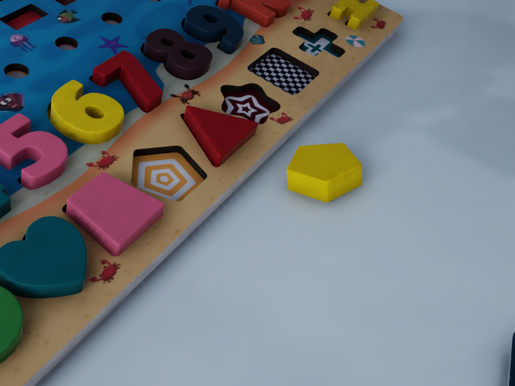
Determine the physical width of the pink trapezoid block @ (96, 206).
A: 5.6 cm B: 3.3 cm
B
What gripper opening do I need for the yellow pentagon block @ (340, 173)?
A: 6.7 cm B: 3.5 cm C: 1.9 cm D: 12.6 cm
B
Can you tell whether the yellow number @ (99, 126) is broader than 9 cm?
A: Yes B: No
B
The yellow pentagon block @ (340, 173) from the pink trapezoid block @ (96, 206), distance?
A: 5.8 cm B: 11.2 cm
B
